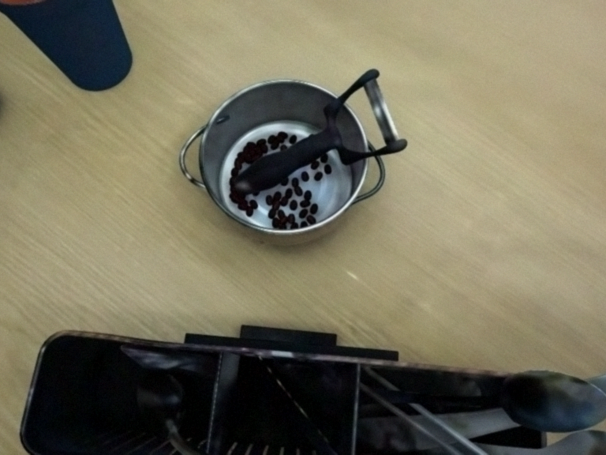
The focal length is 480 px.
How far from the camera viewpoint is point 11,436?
13.23 inches

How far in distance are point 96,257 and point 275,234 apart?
0.506ft

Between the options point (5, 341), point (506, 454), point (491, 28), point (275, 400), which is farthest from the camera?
point (491, 28)

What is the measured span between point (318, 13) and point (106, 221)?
267mm

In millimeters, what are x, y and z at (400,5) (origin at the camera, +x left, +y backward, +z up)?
(-91, -449, 208)

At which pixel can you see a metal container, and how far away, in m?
[252,109], 0.381 m

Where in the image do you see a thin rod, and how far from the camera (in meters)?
[424,431], 0.265 meters

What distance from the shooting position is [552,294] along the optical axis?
36.9 centimetres

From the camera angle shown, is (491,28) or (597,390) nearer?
(597,390)

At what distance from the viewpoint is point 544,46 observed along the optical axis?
1.432ft

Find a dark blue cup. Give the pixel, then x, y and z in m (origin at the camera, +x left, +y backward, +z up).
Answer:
(90,36), at (0.159, -0.355, 0.142)

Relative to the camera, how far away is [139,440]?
28.4cm

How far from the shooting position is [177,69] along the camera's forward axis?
0.427 m

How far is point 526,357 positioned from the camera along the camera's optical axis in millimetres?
355

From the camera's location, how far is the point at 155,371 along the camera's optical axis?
0.319 m

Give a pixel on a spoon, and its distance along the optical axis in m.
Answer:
(536, 400), 0.237 m

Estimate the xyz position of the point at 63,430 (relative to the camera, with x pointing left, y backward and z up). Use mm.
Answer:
(136, -269, -115)

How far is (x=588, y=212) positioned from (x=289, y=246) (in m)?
0.242

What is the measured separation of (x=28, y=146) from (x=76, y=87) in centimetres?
6.6

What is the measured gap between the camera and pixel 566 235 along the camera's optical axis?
1.258 ft

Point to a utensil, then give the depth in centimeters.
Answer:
(170, 364), 29.2 centimeters

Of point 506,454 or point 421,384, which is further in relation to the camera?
point 421,384
